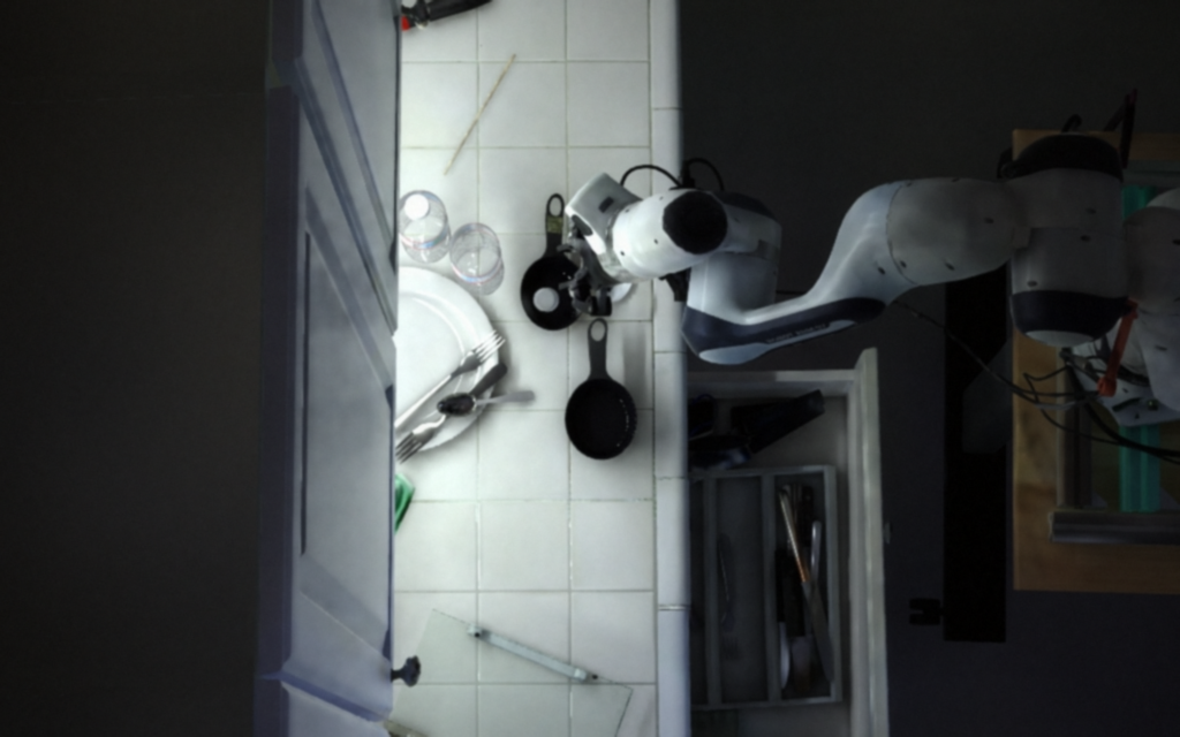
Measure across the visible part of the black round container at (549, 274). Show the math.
Physical span ≈ 14.5 cm
Opposite edges: (546, 213), (552, 330)
Span in pixels = sqrt((552 - 546)^2 + (330 - 213)^2) = 117 px
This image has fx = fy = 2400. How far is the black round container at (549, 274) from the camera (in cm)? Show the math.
Distance from the camera = focal length * physical span / span in pixels = 2400 * 14.5 / 117 = 297.4 cm
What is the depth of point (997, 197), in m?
2.406
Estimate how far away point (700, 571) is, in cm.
309.8
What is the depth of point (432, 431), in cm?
292.4
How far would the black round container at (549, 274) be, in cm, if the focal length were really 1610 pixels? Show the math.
Distance from the camera = focal length * physical span / span in pixels = 1610 * 14.5 / 117 = 199.5 cm
